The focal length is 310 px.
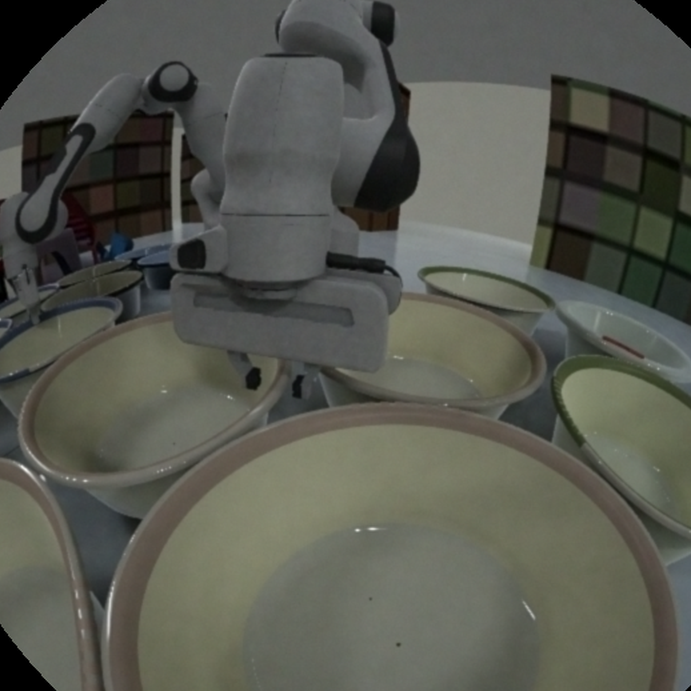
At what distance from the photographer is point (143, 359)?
441 mm

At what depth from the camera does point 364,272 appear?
23.1 centimetres

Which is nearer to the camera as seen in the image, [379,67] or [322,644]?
[322,644]

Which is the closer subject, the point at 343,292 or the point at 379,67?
the point at 343,292

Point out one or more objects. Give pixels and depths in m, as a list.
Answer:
- white basin (603, 331): 0.611 m

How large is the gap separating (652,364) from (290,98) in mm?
602

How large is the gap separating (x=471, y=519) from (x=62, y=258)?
73.82 inches

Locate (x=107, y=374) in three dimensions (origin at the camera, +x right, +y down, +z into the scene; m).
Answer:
(-0.376, 0.037, 0.389)

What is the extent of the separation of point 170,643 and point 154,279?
3.687 ft

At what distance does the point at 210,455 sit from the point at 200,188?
2.568ft

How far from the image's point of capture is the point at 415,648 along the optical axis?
0.16 m

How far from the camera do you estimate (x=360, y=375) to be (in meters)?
0.55

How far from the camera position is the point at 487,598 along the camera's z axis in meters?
0.20

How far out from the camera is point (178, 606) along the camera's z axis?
0.420 feet

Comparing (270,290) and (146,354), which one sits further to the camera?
(146,354)

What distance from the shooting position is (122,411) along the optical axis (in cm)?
40.6

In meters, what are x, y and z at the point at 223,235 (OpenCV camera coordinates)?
(-0.086, -0.077, 0.198)

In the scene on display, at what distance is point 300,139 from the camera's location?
0.17 metres
